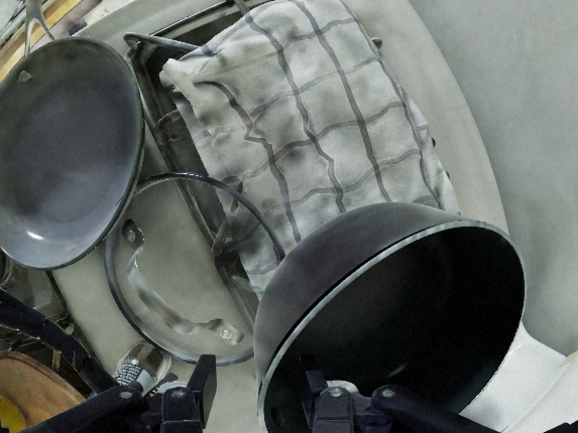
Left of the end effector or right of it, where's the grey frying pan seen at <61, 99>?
left

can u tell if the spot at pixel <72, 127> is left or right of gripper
left

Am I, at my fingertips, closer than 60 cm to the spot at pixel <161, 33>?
yes

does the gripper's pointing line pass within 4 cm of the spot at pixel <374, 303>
no

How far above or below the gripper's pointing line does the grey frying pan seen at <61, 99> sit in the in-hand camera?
up 19.6 cm

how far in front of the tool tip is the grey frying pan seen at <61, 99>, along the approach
~8.1 cm

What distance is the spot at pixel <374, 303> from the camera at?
~18.4 cm

